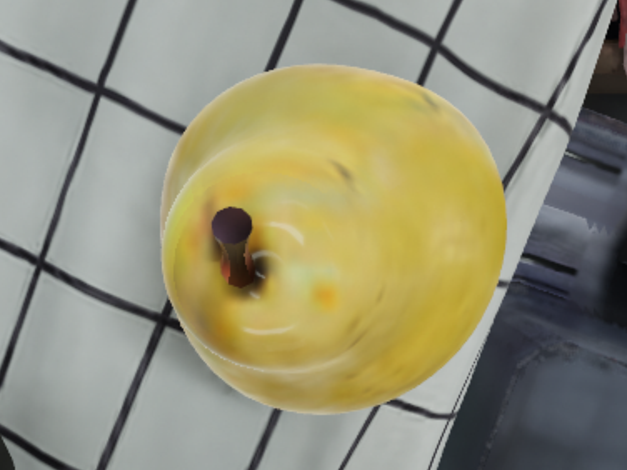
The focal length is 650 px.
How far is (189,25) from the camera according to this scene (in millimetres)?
170

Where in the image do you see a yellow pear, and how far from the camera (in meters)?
(382, 205), 0.097 meters

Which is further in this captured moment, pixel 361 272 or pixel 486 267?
pixel 486 267

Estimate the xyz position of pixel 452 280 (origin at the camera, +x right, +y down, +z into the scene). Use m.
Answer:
(0.025, 0.008, 0.116)

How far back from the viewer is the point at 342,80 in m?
0.12

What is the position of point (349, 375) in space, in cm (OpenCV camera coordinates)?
(0.6, 2.5, 11.5)

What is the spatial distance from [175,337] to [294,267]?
10.2cm

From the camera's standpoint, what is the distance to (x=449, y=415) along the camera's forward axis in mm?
217

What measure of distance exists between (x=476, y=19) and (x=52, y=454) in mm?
163

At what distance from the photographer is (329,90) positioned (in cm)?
12.1

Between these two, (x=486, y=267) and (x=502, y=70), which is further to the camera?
(x=502, y=70)

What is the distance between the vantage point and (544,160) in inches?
7.16

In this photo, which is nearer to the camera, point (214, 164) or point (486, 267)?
point (214, 164)

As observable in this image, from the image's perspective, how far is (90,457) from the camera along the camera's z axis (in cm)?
17.5

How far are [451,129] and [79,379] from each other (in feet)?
0.39

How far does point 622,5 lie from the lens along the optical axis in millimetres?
601

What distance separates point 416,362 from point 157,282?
81mm

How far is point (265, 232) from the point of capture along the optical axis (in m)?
0.08
